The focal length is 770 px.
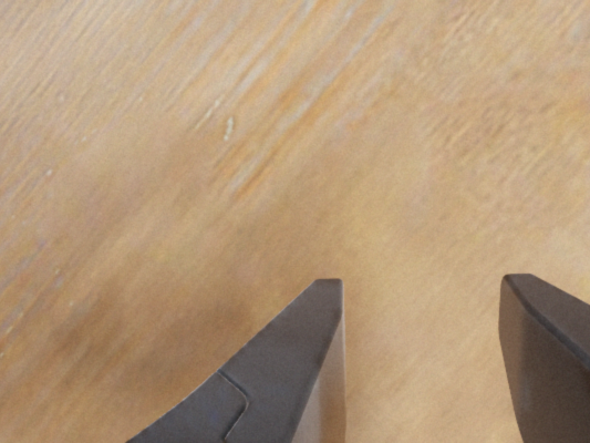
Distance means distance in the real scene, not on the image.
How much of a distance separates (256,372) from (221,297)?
0.330ft

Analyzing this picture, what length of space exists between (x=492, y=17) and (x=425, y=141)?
2.9cm

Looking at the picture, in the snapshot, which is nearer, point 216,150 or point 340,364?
point 340,364

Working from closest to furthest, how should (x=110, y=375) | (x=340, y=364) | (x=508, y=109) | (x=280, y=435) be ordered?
(x=280, y=435), (x=340, y=364), (x=508, y=109), (x=110, y=375)

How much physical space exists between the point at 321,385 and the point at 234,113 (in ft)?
0.341

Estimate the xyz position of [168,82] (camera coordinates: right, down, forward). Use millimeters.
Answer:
(-29, -32, 177)

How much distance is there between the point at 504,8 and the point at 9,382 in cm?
14.6

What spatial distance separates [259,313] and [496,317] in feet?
0.174

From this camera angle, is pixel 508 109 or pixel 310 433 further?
pixel 508 109

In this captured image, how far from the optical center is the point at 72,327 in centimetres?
18.6

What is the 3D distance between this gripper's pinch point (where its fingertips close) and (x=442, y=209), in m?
0.057

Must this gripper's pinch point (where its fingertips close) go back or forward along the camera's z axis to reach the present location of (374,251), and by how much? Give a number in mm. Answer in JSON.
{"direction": "forward", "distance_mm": 57}

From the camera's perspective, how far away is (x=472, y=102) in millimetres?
163

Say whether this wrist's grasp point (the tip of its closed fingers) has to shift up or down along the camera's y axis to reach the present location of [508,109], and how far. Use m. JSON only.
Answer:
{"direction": "up", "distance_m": 0.037}

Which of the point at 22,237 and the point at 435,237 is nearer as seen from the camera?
the point at 435,237

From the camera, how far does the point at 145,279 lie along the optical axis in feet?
0.596

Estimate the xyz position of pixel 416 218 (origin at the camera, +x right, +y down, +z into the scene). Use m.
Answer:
(0.027, -0.001, 0.167)

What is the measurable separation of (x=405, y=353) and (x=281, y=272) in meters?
0.033

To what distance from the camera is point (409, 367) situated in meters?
0.170

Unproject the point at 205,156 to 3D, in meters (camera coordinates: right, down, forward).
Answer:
(-0.021, -0.015, 0.177)

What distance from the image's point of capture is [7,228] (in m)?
0.188

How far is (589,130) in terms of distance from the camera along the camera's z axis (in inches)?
6.24

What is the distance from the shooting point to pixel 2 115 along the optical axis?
0.613ft

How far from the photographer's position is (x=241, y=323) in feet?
0.582

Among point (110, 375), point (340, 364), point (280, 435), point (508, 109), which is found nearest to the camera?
point (280, 435)

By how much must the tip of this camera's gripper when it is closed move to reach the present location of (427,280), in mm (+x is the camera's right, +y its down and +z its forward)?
(11, 0, 55)

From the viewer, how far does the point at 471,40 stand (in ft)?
0.533
